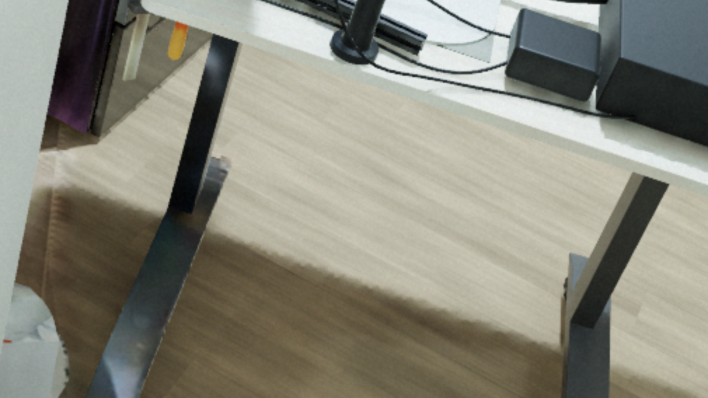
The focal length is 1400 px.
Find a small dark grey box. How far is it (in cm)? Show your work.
Position in the image: (576, 58)
Endpoints: (509, 40), (599, 70)
Apparent size = sqrt((599 - 509)**2 + (70 - 40)**2) = 95 px
True size ~ 13.0 cm
Depth = focal length * true size / apparent size = 1400 * 13.0 / 95 = 191.6 cm
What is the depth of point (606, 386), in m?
2.472
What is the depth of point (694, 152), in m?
1.856
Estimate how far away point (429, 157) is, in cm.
302.5
